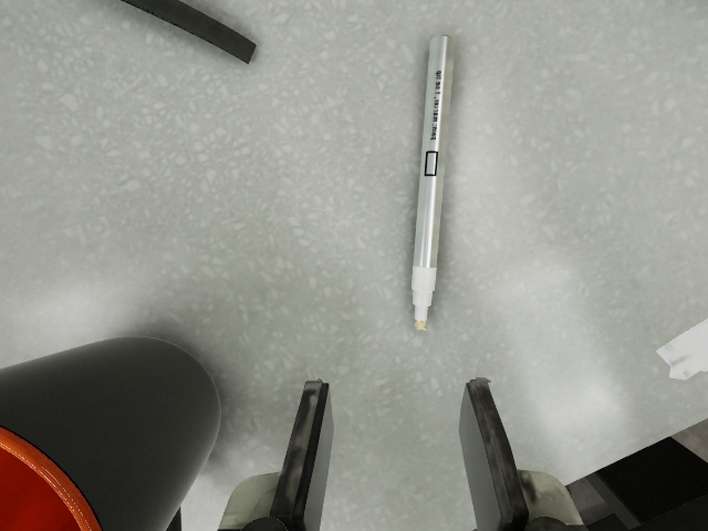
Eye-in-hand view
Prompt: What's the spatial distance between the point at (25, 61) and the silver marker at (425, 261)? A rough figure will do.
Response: 0.20 metres

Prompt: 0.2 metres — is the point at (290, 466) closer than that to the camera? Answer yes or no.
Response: Yes

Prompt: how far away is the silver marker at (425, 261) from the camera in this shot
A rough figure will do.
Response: 0.15 metres

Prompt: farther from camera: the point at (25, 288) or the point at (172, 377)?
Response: The point at (25, 288)

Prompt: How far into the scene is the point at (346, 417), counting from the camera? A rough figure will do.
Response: 0.17 metres

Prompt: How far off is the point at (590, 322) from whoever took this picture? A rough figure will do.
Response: 0.16 metres

